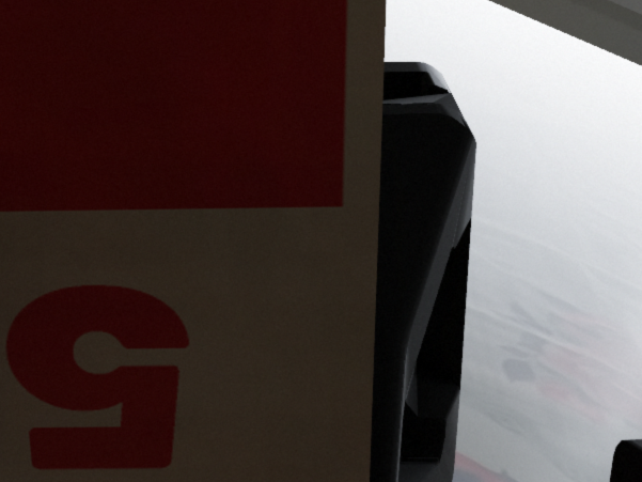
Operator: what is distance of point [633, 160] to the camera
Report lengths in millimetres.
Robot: Maybe 1024 mm.
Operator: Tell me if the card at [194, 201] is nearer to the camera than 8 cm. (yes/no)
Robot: No.
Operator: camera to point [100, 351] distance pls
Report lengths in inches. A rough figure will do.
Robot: I'd estimate 5 in.
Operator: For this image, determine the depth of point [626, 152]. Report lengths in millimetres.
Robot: The camera is 1043 mm from point [626, 152].
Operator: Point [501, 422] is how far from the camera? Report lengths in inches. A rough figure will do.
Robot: Close to 19 in.
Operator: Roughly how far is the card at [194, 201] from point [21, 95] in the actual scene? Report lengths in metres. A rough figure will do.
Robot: It's about 0.02 m.
